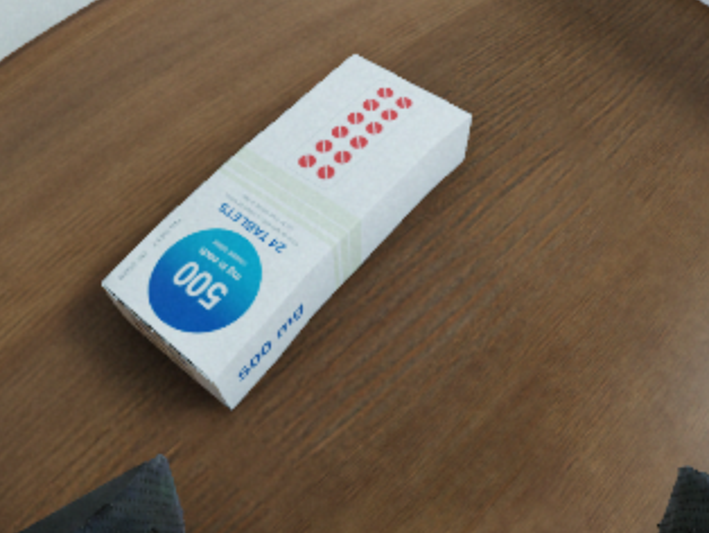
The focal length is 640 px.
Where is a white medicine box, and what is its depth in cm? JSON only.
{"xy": [305, 245], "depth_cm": 17.9}
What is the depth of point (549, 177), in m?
0.231
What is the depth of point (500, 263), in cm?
21.1
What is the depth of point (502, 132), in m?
0.241
